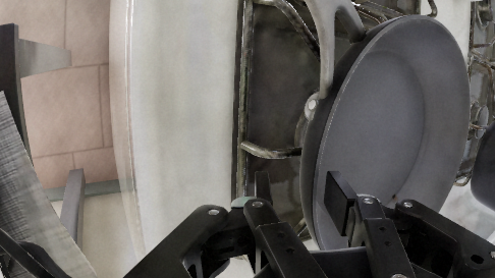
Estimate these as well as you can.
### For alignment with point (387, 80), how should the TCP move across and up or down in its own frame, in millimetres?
Move 88 millimetres right and 58 millimetres up.

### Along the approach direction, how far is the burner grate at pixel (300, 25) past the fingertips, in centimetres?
Approx. 3.6 centimetres.

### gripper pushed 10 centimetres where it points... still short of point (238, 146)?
No.

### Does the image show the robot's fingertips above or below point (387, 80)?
The robot's fingertips appear below point (387, 80) in the image.

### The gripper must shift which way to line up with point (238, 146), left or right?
Left!

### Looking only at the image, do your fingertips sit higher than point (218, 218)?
Yes.

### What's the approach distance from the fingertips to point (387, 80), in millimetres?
Something like 70 millimetres.

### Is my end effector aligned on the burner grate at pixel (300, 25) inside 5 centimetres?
No.

